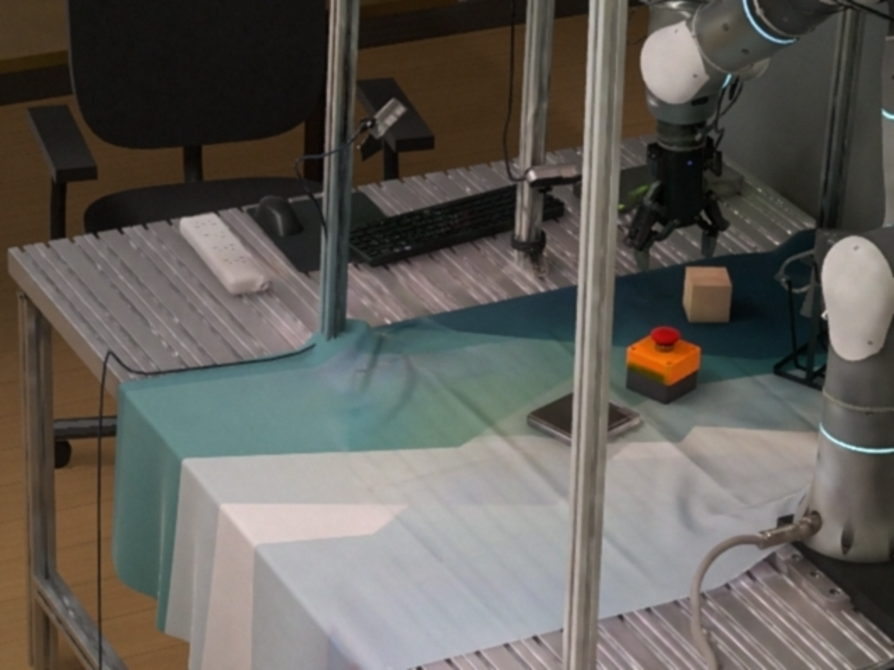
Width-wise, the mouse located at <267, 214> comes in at 0.05 meters.
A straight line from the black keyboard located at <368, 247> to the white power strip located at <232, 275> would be 0.24 meters long.
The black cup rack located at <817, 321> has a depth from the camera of 4.43 meters.
